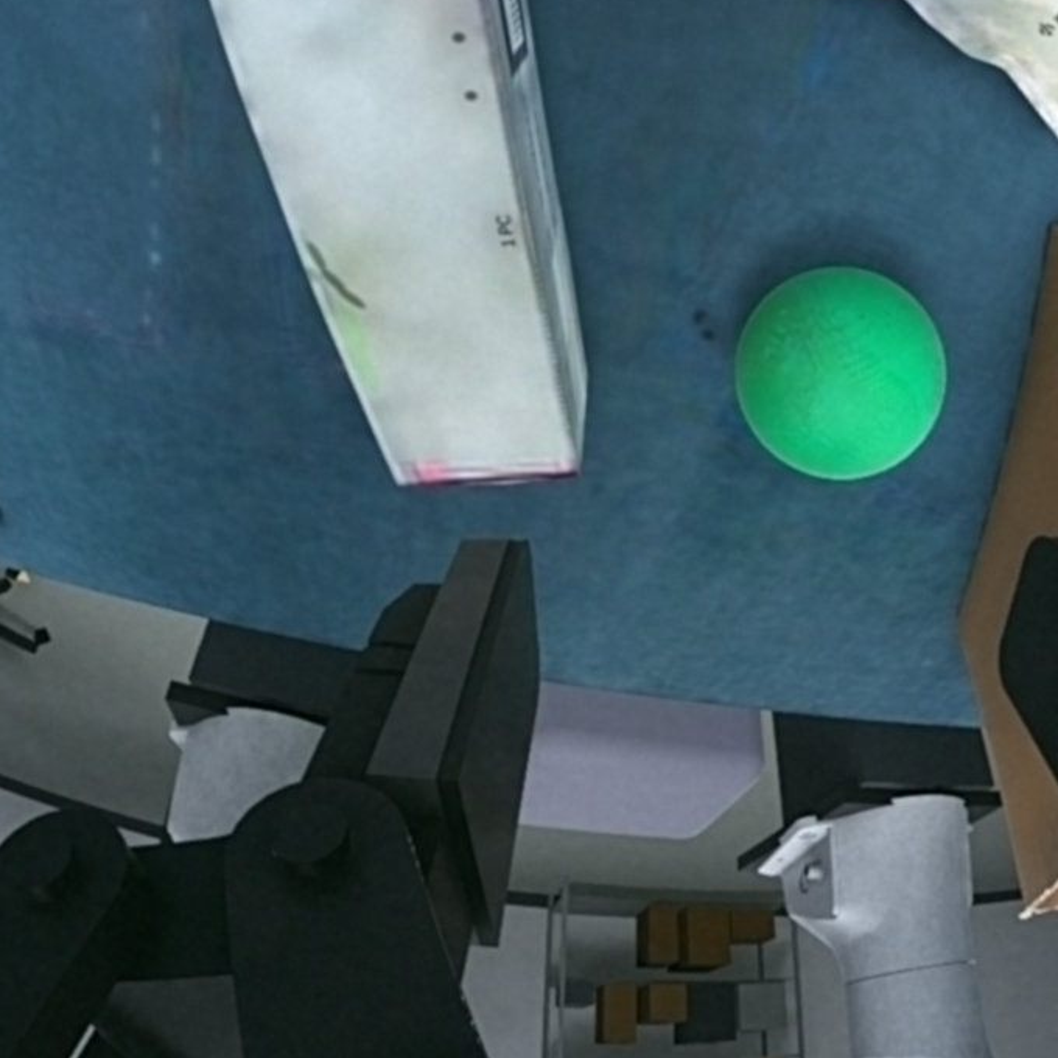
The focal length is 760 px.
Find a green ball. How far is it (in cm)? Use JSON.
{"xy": [830, 408], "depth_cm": 19.0}
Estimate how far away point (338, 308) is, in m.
0.182
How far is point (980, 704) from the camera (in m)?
0.332
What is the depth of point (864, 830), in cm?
55.3
